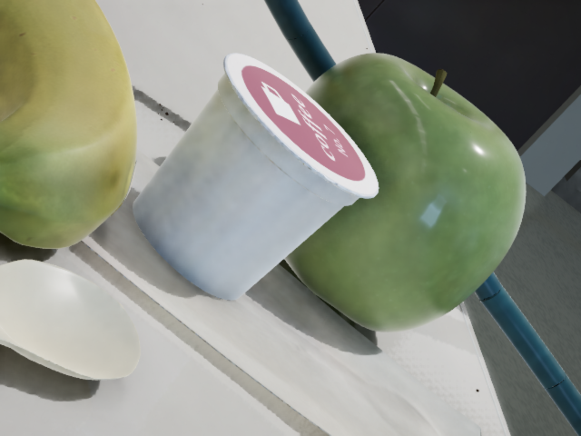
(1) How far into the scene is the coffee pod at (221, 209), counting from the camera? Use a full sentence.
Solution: The z-distance from the camera to the coffee pod at (221, 209) is 56.3 cm.
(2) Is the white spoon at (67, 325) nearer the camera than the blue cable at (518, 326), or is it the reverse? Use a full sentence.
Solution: Comparing how far the white spoon at (67, 325) and the blue cable at (518, 326) are from the camera, the nearer is the white spoon.
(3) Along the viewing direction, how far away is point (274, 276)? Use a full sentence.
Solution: The camera's distance to point (274, 276) comes out to 61.7 cm.
